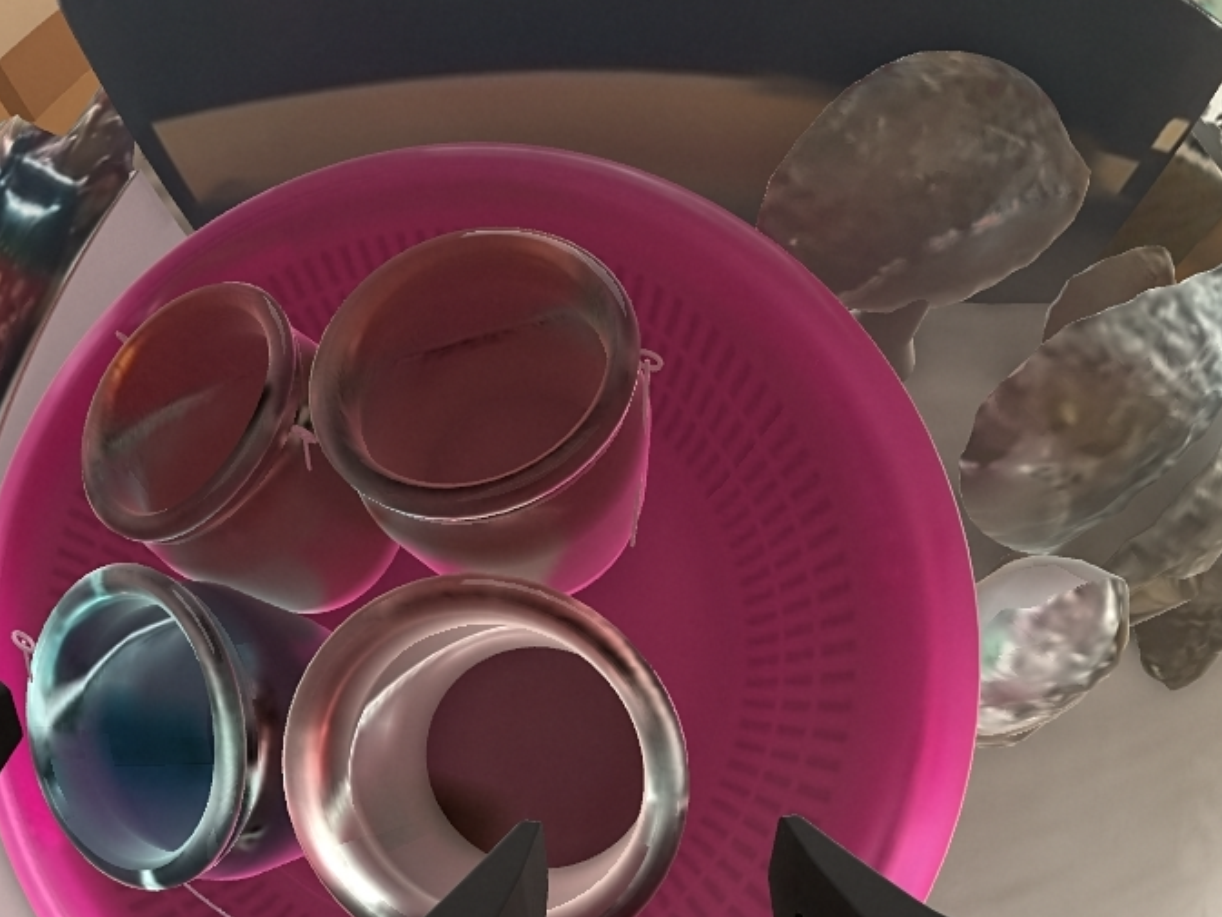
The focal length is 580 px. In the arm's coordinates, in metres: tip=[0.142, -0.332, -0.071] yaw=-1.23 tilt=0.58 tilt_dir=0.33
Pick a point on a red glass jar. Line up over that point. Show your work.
Red glass jar: pixel (482, 393)
Where the gripper would land: (656, 836)
Offset right in the image ~ -0.058 m
Offset up in the image ~ 0.132 m
Image right, in the arm's axes = (cos(yaw), sin(yaw)) = (cos(-1.23), sin(-1.23)) = (0.334, -0.942)
Image up, in the arm's axes = (-sin(yaw), cos(yaw)) = (0.942, 0.334)
Move = offset right * image right + offset up * image up = -0.058 * (0.334, -0.942) + 0.132 * (0.942, 0.334) = (0.105, 0.099) m
New position = tip + move = (0.142, -0.332) + (0.105, 0.099) = (0.247, -0.233) m
Length of the move = sqrt(0.105**2 + 0.099**2) = 0.144 m
Lined up to begin with (within 0.02 m)? 0.144 >= 0.02, so no
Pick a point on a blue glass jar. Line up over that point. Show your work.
Blue glass jar: pixel (124, 703)
Where the gripper would land: (656, 836)
Offset right in the image ~ -0.159 m
Offset up in the image ~ 0.006 m
Image right, in the arm's axes = (cos(yaw), sin(yaw)) = (cos(-1.23), sin(-1.23)) = (0.334, -0.942)
Image up, in the arm's axes = (-sin(yaw), cos(yaw)) = (0.942, 0.334)
Move = offset right * image right + offset up * image up = -0.159 * (0.334, -0.942) + 0.006 * (0.942, 0.334) = (-0.047, 0.152) m
New position = tip + move = (0.142, -0.332) + (-0.047, 0.152) = (0.095, -0.180) m
Length of the move = sqrt((-0.047)**2 + 0.152**2) = 0.159 m
Lined up to begin with (within 0.02 m)? 0.159 >= 0.02, so no
